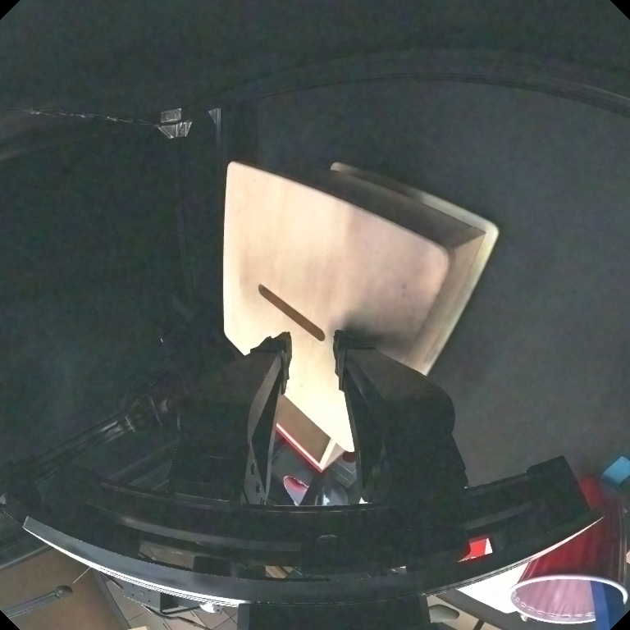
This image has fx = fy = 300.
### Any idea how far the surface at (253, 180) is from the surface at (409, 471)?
6.3in

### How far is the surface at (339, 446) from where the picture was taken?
9.2in

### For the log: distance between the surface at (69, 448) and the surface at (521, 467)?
22.1in

